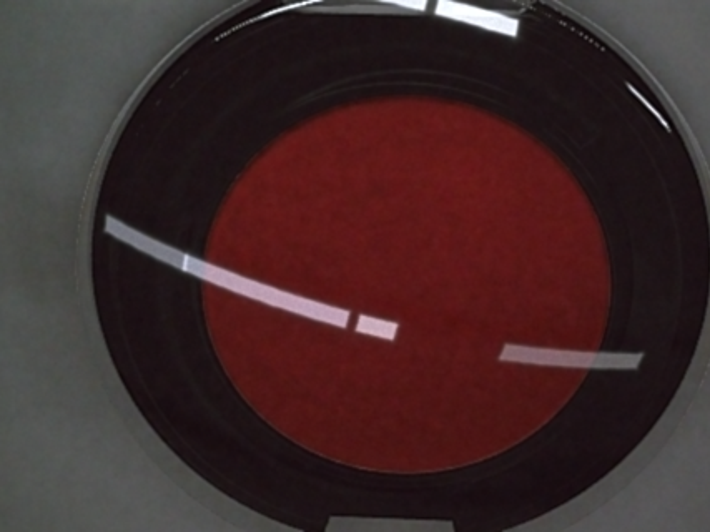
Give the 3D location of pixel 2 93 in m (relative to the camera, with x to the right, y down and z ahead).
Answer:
(-0.035, -0.017, 0.090)

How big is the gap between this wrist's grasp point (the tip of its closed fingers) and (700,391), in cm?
4.0

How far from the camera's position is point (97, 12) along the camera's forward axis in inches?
3.43

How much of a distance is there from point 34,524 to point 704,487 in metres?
0.078

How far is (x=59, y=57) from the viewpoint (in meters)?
0.089

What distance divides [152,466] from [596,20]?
0.068 metres

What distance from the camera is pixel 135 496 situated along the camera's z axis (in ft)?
0.351

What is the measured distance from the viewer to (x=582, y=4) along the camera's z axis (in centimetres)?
8.4

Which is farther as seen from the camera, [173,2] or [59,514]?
[59,514]

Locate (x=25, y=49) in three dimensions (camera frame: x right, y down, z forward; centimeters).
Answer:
(-3.2, -2.1, 8.9)

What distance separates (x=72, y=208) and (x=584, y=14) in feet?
0.178

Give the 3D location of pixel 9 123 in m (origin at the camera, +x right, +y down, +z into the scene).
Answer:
(-0.034, -0.014, 0.092)

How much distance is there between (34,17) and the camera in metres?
0.088

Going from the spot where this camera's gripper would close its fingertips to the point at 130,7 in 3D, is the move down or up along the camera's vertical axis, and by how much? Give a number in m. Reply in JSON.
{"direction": "up", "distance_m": 0.028}

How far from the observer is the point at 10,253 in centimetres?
9.7

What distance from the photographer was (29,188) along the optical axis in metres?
0.094

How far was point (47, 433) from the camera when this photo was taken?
104 mm

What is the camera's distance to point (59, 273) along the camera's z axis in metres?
0.097

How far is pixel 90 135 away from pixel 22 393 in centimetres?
3.1

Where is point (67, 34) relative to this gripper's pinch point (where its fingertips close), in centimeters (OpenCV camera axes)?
(-3.2, -2.6, 1.0)

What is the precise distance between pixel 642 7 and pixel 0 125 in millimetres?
63

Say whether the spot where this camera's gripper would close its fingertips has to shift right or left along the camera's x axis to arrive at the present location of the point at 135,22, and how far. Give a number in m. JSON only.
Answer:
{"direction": "left", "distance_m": 0.025}
